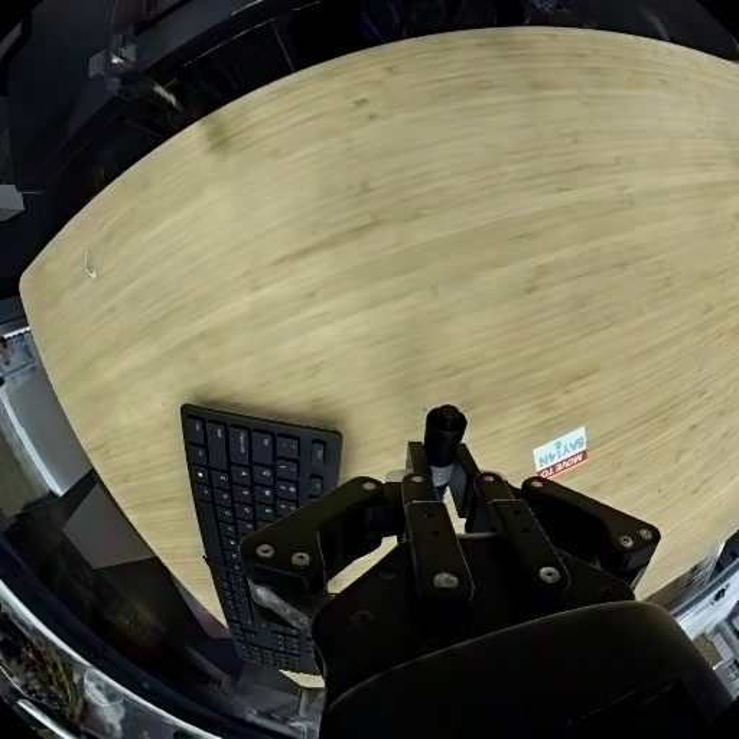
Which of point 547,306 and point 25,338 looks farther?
point 25,338

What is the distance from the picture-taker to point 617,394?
23.5 centimetres

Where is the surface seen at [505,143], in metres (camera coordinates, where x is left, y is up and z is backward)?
(-0.093, 0.154, -0.183)

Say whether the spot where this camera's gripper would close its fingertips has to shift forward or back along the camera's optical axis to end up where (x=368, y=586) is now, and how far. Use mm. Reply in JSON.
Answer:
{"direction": "back", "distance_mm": 97}

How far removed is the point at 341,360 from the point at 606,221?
22.7 centimetres

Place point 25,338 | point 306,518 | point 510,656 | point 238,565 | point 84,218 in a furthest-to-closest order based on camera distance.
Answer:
1. point 25,338
2. point 238,565
3. point 84,218
4. point 306,518
5. point 510,656

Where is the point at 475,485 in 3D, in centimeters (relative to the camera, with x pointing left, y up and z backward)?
(-4.0, -4.4, -11.8)

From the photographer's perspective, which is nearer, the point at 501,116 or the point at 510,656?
the point at 510,656

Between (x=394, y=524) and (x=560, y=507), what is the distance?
61 mm

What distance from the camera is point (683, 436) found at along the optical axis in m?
0.248

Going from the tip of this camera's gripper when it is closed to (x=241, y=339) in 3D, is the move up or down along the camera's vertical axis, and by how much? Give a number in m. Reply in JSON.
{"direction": "up", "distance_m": 0.067}

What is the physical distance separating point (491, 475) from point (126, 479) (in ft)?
1.138

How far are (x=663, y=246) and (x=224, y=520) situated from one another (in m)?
0.441

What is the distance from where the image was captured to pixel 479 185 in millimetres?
194

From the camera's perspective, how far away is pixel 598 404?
23.8cm

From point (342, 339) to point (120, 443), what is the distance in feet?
0.807

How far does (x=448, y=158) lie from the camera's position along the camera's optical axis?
0.189 metres

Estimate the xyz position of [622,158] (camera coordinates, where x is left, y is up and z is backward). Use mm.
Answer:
(-198, 165, -176)

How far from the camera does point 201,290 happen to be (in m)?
0.220

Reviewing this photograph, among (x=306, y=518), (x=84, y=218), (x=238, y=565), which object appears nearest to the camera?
(x=306, y=518)

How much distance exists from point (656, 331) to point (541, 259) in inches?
5.25

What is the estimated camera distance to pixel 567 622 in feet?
0.100

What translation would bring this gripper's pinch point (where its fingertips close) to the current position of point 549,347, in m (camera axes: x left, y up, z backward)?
(-0.099, 0.062, -0.059)

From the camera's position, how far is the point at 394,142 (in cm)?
18.7

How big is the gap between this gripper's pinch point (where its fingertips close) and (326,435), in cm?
8.6

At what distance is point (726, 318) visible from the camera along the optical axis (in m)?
0.207

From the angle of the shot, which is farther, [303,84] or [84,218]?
[84,218]
